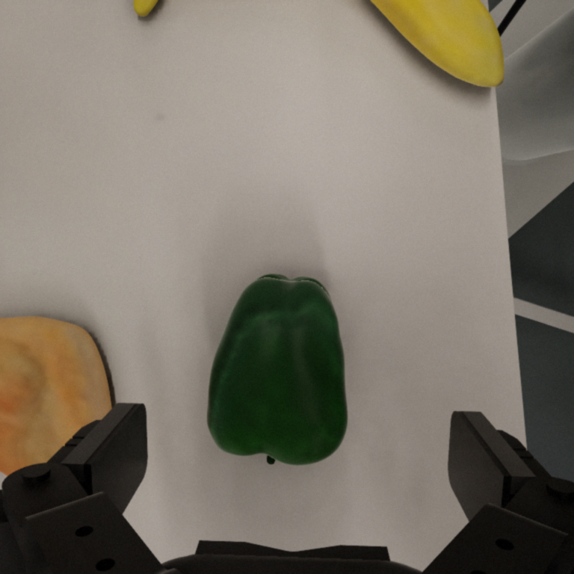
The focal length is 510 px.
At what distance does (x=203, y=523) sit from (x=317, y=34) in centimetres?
29.8

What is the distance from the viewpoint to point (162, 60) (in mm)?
281

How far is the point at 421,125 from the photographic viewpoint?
281 millimetres

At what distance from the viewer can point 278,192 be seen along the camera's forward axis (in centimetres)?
29.0

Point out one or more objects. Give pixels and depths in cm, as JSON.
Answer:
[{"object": "green pepper", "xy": [272, 413], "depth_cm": 24.4}]

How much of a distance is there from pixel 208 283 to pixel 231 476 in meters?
0.122

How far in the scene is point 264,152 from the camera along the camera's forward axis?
28.6 centimetres

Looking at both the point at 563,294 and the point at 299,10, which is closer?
the point at 299,10

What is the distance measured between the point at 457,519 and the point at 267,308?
190mm

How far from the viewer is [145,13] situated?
10.61 inches

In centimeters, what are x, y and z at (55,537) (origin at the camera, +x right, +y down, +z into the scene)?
(-3.4, 3.6, 7.5)

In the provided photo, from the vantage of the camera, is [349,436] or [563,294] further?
[563,294]

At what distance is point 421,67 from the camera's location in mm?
276

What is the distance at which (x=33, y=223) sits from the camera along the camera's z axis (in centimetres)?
29.8

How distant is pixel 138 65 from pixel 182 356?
167mm

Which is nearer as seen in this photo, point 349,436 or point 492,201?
point 492,201

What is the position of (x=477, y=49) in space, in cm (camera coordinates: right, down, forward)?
(9.2, -11.5, 24.7)

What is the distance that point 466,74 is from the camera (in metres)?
0.255
